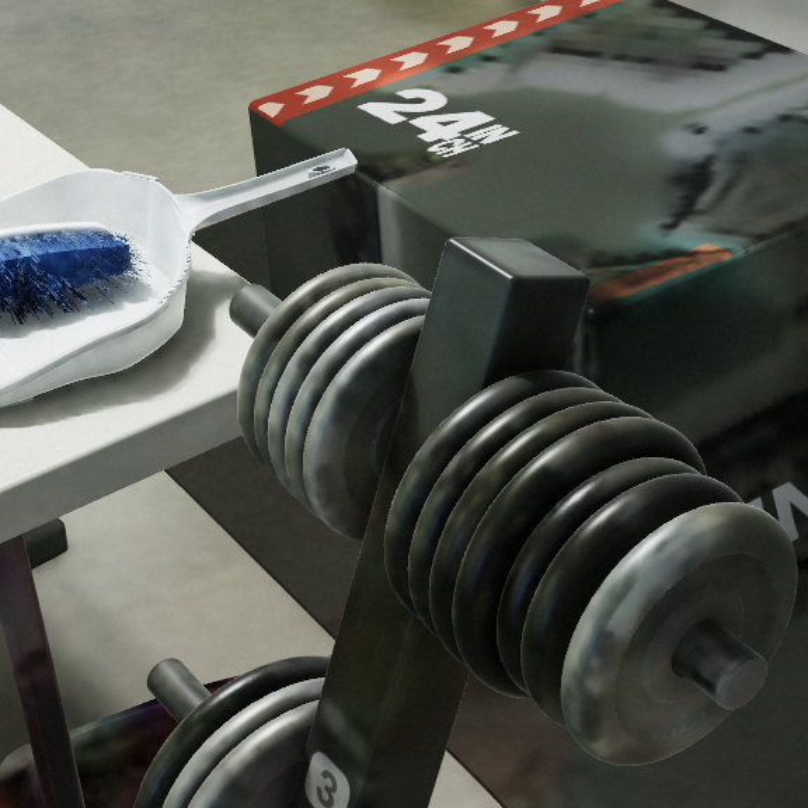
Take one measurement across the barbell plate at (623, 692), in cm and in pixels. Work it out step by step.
True size ≈ 12.1 cm
Edges: (587, 751), (769, 513)
Size in pixels = √((769 - 587)² + (751 - 513)²) = 300 px
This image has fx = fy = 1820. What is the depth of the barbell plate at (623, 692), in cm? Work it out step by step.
Depth = focal length × true size / size in pixels = 1820 × 12.1 / 300 = 73.4 cm
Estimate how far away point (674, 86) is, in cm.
239.0
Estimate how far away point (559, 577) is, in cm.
72.5
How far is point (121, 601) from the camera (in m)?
2.417
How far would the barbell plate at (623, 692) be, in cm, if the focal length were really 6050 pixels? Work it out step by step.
Depth = focal length × true size / size in pixels = 6050 × 12.1 / 300 = 244.0 cm
